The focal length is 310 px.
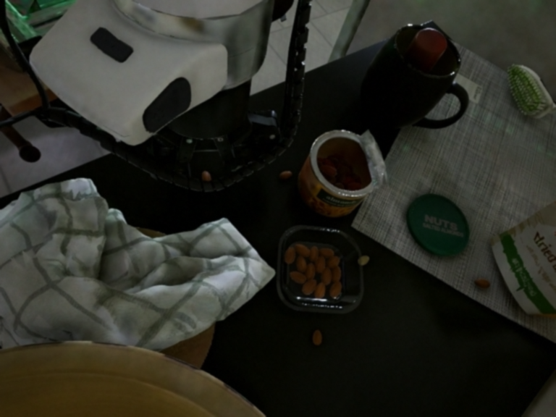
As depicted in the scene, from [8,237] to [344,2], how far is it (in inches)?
80.43

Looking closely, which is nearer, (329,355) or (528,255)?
(329,355)

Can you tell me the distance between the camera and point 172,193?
362 mm

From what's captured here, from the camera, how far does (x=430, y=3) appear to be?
69.6cm

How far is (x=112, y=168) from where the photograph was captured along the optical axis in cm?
36.0

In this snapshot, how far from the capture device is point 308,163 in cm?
34.8

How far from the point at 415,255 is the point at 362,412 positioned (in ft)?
0.605

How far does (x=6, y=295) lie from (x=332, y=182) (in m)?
0.316

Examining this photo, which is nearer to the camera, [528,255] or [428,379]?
[428,379]

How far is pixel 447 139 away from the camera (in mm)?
473

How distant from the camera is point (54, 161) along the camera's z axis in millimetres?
1111

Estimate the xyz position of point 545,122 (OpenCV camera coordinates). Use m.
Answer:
(0.458, -0.147, 0.531)

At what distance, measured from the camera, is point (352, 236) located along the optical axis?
383mm

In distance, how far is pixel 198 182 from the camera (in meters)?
0.278

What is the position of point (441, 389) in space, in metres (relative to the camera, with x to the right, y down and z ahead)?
(0.175, 0.194, 0.332)

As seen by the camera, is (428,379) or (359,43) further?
(359,43)

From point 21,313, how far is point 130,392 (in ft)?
0.323

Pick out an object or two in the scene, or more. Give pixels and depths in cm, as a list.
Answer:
- green lid (430, 212): 40.7 cm
- black mug (386, 90): 38.9 cm
- orange container (324, 146): 38.7 cm
